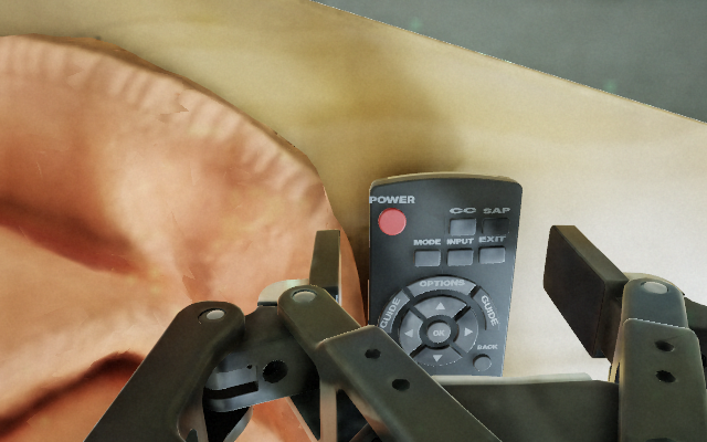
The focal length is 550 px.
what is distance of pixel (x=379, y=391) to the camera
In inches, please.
3.3 inches
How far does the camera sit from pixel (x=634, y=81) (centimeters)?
40.6 centimeters
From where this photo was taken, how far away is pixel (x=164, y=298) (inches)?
6.1 inches
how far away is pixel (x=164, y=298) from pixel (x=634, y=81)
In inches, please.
15.0 inches
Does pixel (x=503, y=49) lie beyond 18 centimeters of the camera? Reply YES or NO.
YES
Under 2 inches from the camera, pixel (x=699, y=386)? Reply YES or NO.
NO
